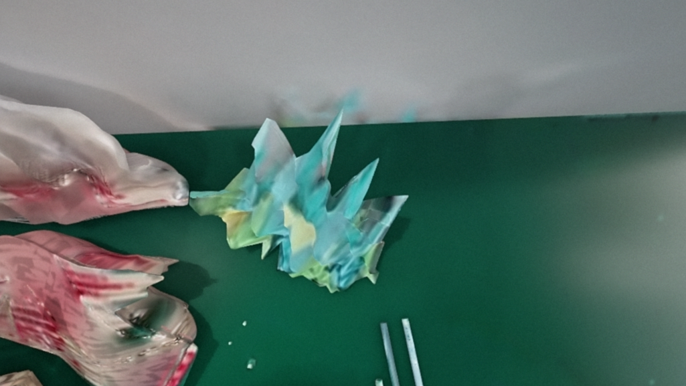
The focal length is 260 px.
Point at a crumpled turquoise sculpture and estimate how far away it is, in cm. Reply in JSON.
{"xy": [270, 191], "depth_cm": 27.8}
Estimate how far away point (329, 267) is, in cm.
30.9
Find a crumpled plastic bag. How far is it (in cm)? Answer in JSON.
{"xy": [88, 315], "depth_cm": 22.3}
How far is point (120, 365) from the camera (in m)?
0.232
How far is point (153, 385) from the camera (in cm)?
24.3
